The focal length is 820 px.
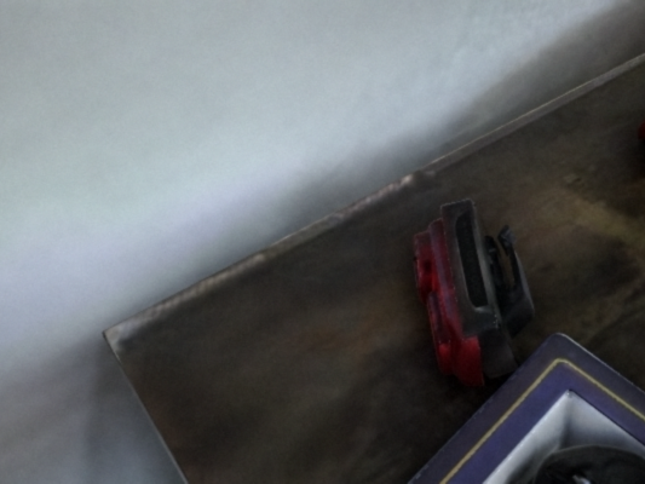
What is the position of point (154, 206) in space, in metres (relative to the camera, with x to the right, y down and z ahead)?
(-0.060, -0.013, 0.290)

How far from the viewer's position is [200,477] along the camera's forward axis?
11.32 inches

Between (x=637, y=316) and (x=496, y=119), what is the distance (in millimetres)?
113

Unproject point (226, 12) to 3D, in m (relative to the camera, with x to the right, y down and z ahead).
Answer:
(-0.029, -0.070, 0.248)

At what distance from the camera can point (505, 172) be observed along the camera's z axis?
0.372m

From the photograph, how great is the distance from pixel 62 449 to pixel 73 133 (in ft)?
0.589

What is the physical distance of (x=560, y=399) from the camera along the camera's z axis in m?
0.278

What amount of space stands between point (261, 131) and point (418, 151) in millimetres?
95

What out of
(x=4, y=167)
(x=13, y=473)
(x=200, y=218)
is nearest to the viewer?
(x=4, y=167)

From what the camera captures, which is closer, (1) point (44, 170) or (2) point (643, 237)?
(1) point (44, 170)

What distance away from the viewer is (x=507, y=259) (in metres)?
0.343

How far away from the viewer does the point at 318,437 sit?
296 millimetres

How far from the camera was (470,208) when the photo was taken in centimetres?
31.1

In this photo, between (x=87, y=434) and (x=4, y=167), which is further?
(x=87, y=434)

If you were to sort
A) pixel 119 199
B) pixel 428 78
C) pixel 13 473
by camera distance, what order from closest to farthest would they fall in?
pixel 119 199, pixel 428 78, pixel 13 473

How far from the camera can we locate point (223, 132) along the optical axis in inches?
11.18

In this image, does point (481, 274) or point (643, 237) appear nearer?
point (481, 274)

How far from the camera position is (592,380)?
0.922ft

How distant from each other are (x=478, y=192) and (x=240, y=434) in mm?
152

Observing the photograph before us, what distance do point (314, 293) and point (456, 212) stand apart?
0.067 m

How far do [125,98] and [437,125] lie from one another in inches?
6.14

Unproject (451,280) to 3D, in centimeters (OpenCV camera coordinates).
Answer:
(4.7, 1.4, 29.7)

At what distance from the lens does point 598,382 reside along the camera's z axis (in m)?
0.281
